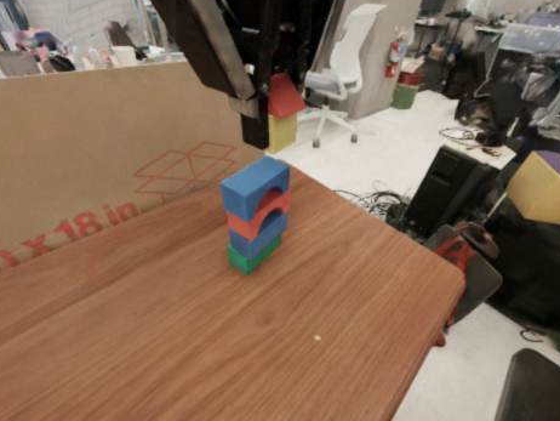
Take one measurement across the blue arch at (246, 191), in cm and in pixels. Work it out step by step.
Real size: about 6.8 cm
Edge pixels: (225, 209), (284, 162)
Size in pixels = sqrt((284 - 225)^2 + (209 - 162)^2) = 75 px
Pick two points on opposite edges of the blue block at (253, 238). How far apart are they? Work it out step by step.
Real size: about 6.5 cm
Edge pixels: (231, 248), (287, 224)
Size in pixels = sqrt((287 - 231)^2 + (248 - 224)^2) = 61 px
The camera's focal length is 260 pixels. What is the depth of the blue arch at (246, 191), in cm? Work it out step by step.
Depth = focal length * real size / size in pixels = 260 * 6.8 / 75 = 23.6 cm
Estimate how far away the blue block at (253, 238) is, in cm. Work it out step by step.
Depth = focal length * real size / size in pixels = 260 * 6.5 / 61 = 27.7 cm
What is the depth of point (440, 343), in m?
0.95
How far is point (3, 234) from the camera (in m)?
0.27
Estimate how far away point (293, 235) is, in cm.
32.8
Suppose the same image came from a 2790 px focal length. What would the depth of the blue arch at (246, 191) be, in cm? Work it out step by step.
Depth = focal length * real size / size in pixels = 2790 * 6.8 / 75 = 253.0 cm
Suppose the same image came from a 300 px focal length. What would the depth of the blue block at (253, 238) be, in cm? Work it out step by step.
Depth = focal length * real size / size in pixels = 300 * 6.5 / 61 = 32.0 cm
